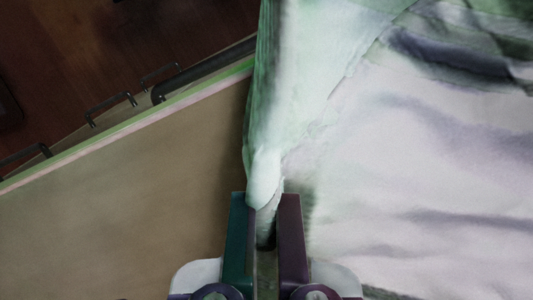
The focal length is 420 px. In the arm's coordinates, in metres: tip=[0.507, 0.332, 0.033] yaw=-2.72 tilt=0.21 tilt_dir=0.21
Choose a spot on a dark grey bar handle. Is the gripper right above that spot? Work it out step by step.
Dark grey bar handle: at (185, 79)
Where the gripper would land: (281, 176)
Offset right in the image ≈ -0.080 m
Offset up in the image ≈ 0.001 m
Image right, in the arm's axes = (cos(yaw), sin(yaw)) = (cos(-2.72), sin(-2.72)) = (-0.912, -0.409)
Image up, in the arm's axes = (-sin(yaw), cos(yaw)) = (0.409, -0.912)
Move = offset right × image right + offset up × image up = -0.080 × (-0.912, -0.409) + 0.001 × (0.409, -0.912) = (0.073, 0.032) m
New position = tip + move = (0.507, 0.332) + (0.073, 0.032) = (0.580, 0.364) m
Distance to move = √(0.073² + 0.032²) = 0.080 m
Lined up (within 0.02 m)? 0.080 ≥ 0.02, so no
